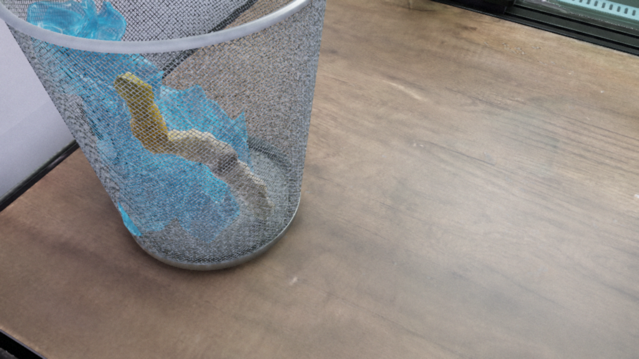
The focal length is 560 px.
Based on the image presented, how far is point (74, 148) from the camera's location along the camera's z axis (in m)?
0.646

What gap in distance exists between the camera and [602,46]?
2.567 ft

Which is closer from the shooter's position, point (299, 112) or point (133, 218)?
point (299, 112)

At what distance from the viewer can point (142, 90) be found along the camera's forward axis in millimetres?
336

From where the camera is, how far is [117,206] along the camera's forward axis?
488 mm

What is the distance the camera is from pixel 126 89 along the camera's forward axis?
0.337 metres

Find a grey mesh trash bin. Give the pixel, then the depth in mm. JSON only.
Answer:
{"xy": [173, 256], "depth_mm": 509}

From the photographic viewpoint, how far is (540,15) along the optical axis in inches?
32.66

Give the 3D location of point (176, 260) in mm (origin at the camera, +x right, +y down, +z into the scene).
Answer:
(-132, 75, 514)

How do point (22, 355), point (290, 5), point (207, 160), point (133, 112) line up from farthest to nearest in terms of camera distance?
point (22, 355)
point (207, 160)
point (133, 112)
point (290, 5)

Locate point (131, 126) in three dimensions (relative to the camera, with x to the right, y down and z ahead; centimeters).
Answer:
(-12.8, -3.6, 38.1)

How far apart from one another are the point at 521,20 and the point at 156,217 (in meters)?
0.624

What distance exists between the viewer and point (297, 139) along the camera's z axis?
455 millimetres

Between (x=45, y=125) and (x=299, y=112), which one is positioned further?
(x=45, y=125)

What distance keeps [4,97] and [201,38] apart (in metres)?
0.393

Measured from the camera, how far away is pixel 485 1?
0.836 m

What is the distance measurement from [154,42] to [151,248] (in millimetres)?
280

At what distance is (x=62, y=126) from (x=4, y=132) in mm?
79
